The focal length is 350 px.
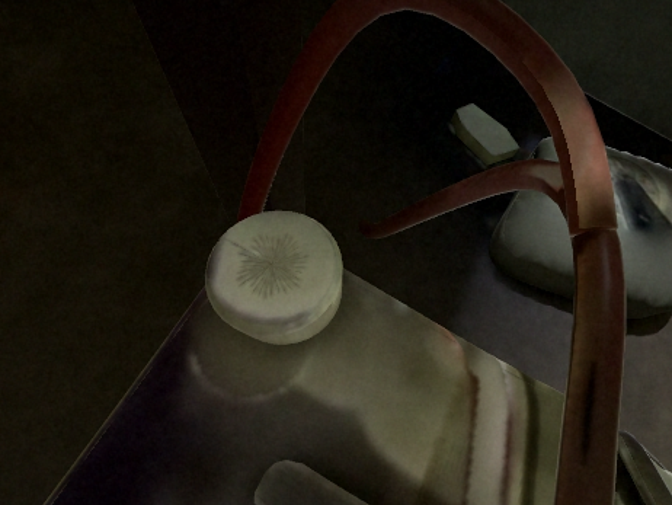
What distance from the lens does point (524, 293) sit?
40.4cm

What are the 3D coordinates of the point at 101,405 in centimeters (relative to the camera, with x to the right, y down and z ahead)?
(-20.0, 14.0, 34.2)

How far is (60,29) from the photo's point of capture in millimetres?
510

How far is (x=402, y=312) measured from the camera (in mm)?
140

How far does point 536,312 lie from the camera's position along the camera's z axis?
395 millimetres

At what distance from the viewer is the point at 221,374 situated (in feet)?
0.40

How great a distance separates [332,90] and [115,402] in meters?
0.44

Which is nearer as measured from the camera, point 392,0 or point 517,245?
point 392,0

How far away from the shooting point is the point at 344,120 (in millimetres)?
489

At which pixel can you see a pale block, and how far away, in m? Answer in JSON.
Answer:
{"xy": [473, 120], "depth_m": 0.481}

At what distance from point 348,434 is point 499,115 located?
0.54 meters

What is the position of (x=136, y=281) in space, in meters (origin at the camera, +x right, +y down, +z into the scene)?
(-0.190, 0.034, 0.389)

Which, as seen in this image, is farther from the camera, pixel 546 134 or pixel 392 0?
pixel 546 134

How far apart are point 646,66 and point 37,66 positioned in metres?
0.73

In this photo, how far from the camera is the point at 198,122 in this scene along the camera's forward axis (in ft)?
0.70

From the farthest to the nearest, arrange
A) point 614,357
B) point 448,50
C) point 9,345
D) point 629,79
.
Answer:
point 448,50 > point 629,79 > point 9,345 > point 614,357

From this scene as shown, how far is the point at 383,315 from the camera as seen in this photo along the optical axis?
0.14 metres

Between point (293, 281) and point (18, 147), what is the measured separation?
1.541 feet
